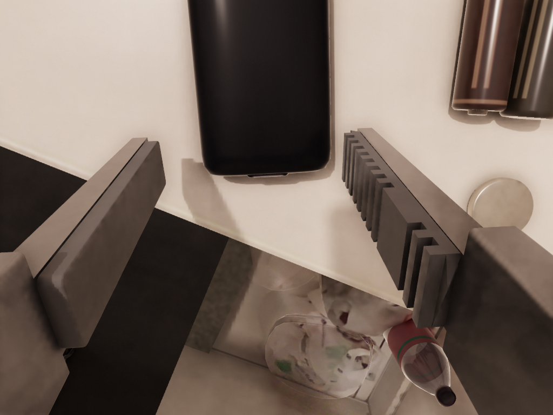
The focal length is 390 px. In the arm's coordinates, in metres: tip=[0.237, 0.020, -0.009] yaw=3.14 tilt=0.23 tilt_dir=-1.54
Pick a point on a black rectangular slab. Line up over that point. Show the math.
Black rectangular slab: pixel (248, 104)
Spot straight below the gripper: (255, 156)
Offset right in the picture ~ 0.000 m
Offset up in the picture ~ 0.013 m
Picture right, in the arm's axes = (cos(yaw), sin(yaw)) = (cos(3.14), sin(3.14)) = (-1.000, 0.002)
Picture up, in the arm's axes = (-sin(yaw), cos(yaw)) = (-0.002, -1.000)
Move = offset right * picture right + offset up * picture up = 0.000 * (-1.000, 0.002) + 0.013 * (-0.002, -1.000) = (0.000, -0.013) m
Target = tip + move = (0.237, 0.020) + (0.000, -0.013) = (0.237, 0.007) m
Length of the move = sqrt(0.000**2 + (-0.013)**2) = 0.013 m
Lined up to begin with (within 0.02 m)? 0.013 < 0.02, so yes
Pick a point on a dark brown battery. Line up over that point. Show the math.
Dark brown battery: pixel (493, 61)
Spot straight below the gripper: (255, 156)
Offset right in the picture ~ 0.064 m
Offset up in the picture ~ 0.021 m
Picture right, in the arm's axes = (cos(yaw), sin(yaw)) = (cos(3.14), sin(3.14)) = (-1.000, 0.002)
Picture up, in the arm's axes = (-sin(yaw), cos(yaw)) = (-0.002, -1.000)
Move = offset right * picture right + offset up * picture up = 0.064 * (-1.000, 0.002) + 0.021 * (-0.002, -1.000) = (-0.064, -0.021) m
Target = tip + move = (0.237, 0.020) + (-0.064, -0.021) = (0.173, -0.001) m
Length of the move = sqrt((-0.064)**2 + (-0.021)**2) = 0.067 m
Lined up to begin with (within 0.02 m)? 0.067 >= 0.02, so no
